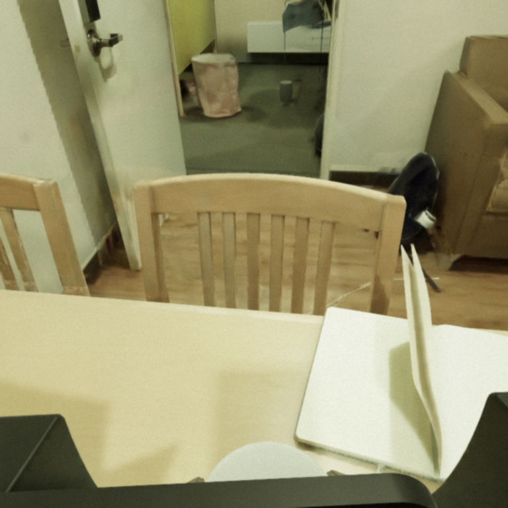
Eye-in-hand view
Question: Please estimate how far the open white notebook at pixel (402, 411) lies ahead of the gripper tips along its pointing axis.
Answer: 10.1 inches.

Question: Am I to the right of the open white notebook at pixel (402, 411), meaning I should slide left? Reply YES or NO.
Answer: NO.

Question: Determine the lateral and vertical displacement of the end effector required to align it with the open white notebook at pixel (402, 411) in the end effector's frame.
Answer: Right by 6.7 inches, down by 7.8 inches.

